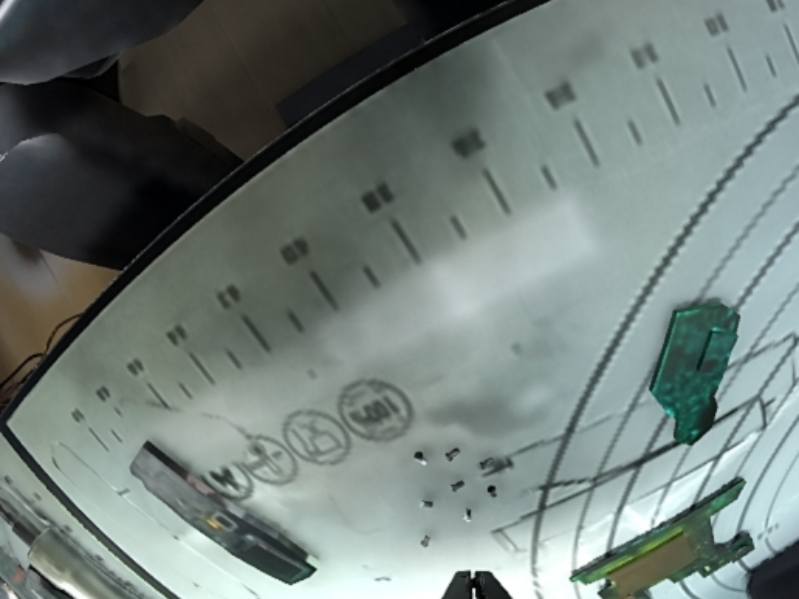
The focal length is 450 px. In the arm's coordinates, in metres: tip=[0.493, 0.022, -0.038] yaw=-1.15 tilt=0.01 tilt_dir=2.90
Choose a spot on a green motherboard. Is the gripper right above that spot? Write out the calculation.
Green motherboard: at (632, 573)
Going straight down, the gripper lands at: (469, 520)
Gap right in the image ≈ 0.057 m
Gap up in the image ≈ -0.036 m
Image right, in the arm's axes = (cos(yaw), sin(yaw)) = (cos(-1.15), sin(-1.15)) = (0.408, -0.913)
Image up, in the arm's axes = (-sin(yaw), cos(yaw)) = (0.913, 0.408)
Move = gap right × image right + gap up × image up = 0.057 × (0.408, -0.913) + (-0.036) × (0.913, 0.408) = (-0.010, -0.067) m
Target = tip + move = (0.493, 0.022) + (-0.010, -0.067) = (0.483, -0.045) m
Length of the move = √((-0.010)² + (-0.067)²) = 0.068 m
Lined up (within 0.02 m)? 0.068 ≥ 0.02, so no
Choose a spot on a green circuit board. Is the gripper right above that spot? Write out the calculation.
Green circuit board: at (699, 378)
Going straight down, the gripper lands at: (469, 520)
Gap right in the image ≈ 0.055 m
Gap up in the image ≈ 0.044 m
Image right, in the arm's axes = (cos(yaw), sin(yaw)) = (cos(-1.15), sin(-1.15)) = (0.408, -0.913)
Image up, in the arm's axes = (-sin(yaw), cos(yaw)) = (0.913, 0.408)
Move = gap right × image right + gap up × image up = 0.055 × (0.408, -0.913) + 0.044 × (0.913, 0.408) = (0.063, -0.032) m
Target = tip + move = (0.493, 0.022) + (0.063, -0.032) = (0.556, -0.010) m
Length of the move = √(0.063² + (-0.032)²) = 0.071 m
Lined up (within 0.02 m)? 0.071 ≥ 0.02, so no
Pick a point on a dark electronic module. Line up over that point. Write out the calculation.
Dark electronic module: at (149, 468)
Going straight down, the gripper lands at: (469, 520)
Gap right in the image ≈ -0.094 m
Gap up in the image ≈ 0.010 m
Image right, in the arm's axes = (cos(yaw), sin(yaw)) = (cos(-1.15), sin(-1.15)) = (0.408, -0.913)
Image up, in the arm's axes = (-sin(yaw), cos(yaw)) = (0.913, 0.408)
Move = gap right × image right + gap up × image up = -0.094 × (0.408, -0.913) + 0.010 × (0.913, 0.408) = (-0.029, 0.090) m
Target = tip + move = (0.493, 0.022) + (-0.029, 0.090) = (0.464, 0.112) m
Length of the move = √((-0.029)² + 0.090²) = 0.095 m
Lined up before the move (within 0.02 m)? 0.095 ≥ 0.02, so no
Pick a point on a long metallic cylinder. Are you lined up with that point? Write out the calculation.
Long metallic cylinder: at (99, 592)
Going straight down, the gripper lands at: (469, 520)
Gap right in the image ≈ -0.164 m
Gap up in the image ≈ -0.078 m
Image right, in the arm's axes = (cos(yaw), sin(yaw)) = (cos(-1.15), sin(-1.15)) = (0.408, -0.913)
Image up, in the arm's axes = (-sin(yaw), cos(yaw)) = (0.913, 0.408)
Move = gap right × image right + gap up × image up = -0.164 × (0.408, -0.913) + (-0.078) × (0.913, 0.408) = (-0.138, 0.118) m
Target = tip + move = (0.493, 0.022) + (-0.138, 0.118) = (0.355, 0.140) m
Length of the move = √((-0.138)² + 0.118²) = 0.182 m
Lined up (within 0.02 m)? 0.182 ≥ 0.02, so no
